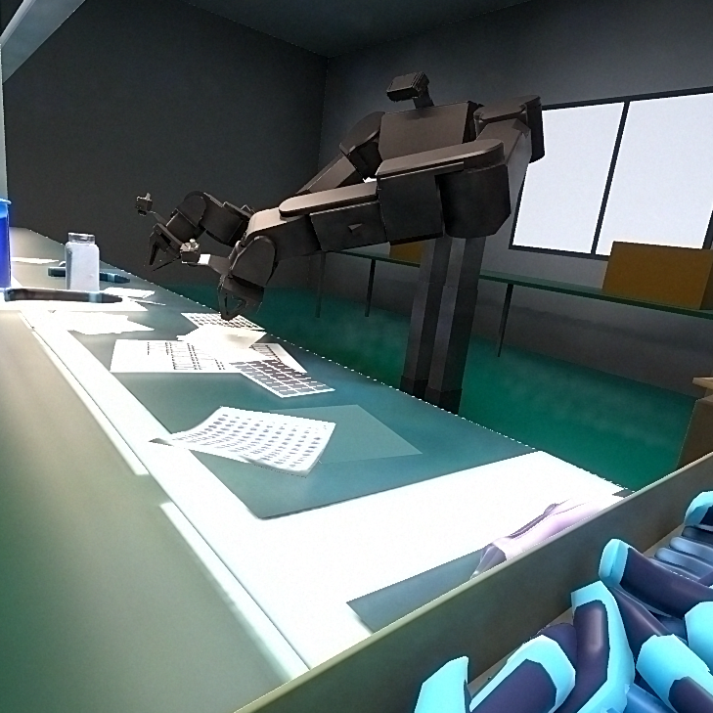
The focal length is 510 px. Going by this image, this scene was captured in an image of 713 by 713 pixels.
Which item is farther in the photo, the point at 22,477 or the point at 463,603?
the point at 22,477

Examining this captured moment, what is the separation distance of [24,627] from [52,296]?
34.27 inches

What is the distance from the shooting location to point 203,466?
0.41m

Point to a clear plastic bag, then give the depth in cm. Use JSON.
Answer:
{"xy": [359, 429], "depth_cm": 53.1}

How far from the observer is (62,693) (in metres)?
0.21

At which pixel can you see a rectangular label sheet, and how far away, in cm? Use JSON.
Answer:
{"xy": [285, 376], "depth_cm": 68.4}

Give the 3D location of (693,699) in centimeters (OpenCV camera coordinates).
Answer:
(12.9, 13.1, 19.3)

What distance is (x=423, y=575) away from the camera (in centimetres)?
31.5

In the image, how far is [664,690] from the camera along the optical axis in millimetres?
205

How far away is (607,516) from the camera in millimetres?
299

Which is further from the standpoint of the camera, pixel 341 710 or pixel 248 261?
pixel 248 261

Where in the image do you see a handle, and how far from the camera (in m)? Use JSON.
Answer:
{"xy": [655, 652], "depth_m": 0.212}

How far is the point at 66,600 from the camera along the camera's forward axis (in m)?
0.26

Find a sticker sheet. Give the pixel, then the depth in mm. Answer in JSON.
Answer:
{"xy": [296, 439], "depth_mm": 482}

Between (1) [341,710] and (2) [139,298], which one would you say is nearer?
(1) [341,710]

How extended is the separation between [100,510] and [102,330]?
536 mm

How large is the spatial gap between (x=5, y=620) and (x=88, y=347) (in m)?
0.53

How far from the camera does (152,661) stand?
0.766ft

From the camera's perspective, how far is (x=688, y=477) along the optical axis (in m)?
0.38

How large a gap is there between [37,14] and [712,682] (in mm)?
2105

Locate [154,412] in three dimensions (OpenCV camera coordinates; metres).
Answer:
(-0.205, 0.056, 0.518)
